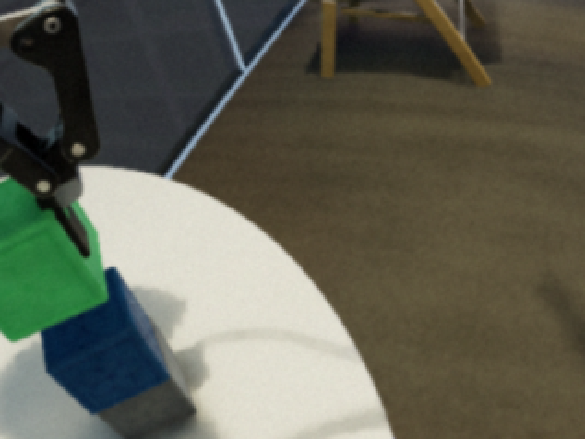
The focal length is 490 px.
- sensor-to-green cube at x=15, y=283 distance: 179 mm
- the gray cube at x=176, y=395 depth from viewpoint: 282 mm
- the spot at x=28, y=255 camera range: 174 mm
